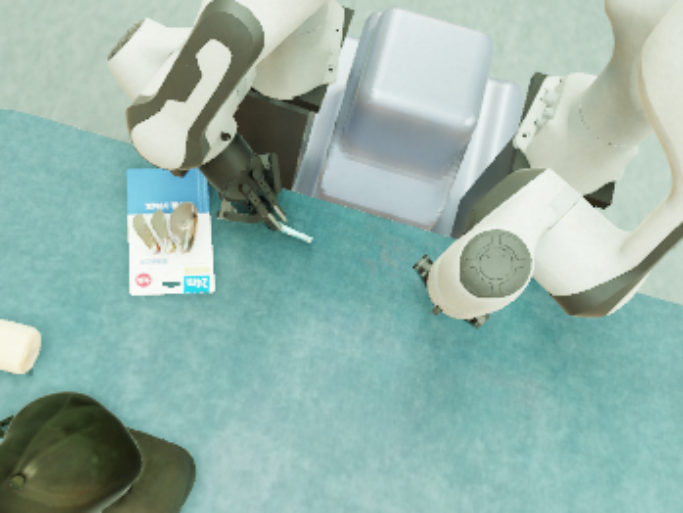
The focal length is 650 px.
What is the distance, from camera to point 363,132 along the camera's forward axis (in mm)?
1182

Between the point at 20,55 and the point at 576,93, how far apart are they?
153.4cm

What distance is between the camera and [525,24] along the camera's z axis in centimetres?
217.2

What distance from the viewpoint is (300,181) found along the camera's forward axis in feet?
4.735

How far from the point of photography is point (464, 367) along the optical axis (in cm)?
99.4

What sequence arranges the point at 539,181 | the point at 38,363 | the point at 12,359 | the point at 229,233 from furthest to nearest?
the point at 229,233 > the point at 38,363 > the point at 12,359 > the point at 539,181

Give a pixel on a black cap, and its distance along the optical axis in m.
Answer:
(71, 455), 0.755 m

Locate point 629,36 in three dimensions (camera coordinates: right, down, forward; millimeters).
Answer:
(343, -263, 836)

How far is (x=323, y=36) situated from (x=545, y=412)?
0.657 meters

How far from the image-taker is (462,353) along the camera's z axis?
3.284ft

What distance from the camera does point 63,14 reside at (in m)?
1.898

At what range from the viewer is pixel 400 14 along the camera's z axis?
1.155 meters

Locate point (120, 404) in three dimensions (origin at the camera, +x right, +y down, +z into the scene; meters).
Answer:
(-0.312, 0.209, 0.884)

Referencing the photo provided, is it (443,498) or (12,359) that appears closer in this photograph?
(12,359)

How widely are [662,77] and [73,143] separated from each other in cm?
81.4

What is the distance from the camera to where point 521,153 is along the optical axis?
3.659 ft

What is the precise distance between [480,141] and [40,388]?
110.2cm

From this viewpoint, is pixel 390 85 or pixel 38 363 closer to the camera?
pixel 38 363
